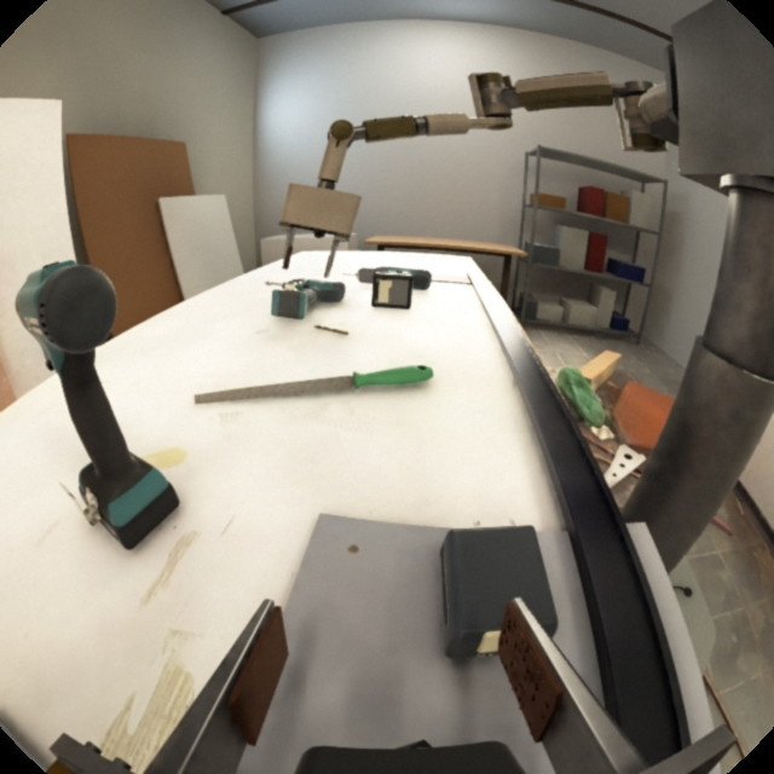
Input: what's the in-plane offset to the teal cordless drill located at (50, 300) from the tool tip's line
(in cm)
Output: Left 17.2 cm, up 13.2 cm.
Input: Lateral shift needed to align the end effector with pixel (292, 602)? (in cm)
Output: Left 6.1 cm.
Input: Test item: indicate whether pixel (29, 485) is located left or right of the gripper.
Output: Left.
Input: How far is the green handled file located at (393, 373) from where the fingertips are? (in cm)
Output: 34.9 cm.
Input: do i go right to grab pixel (318, 489)? (Y/N)
Output: N.
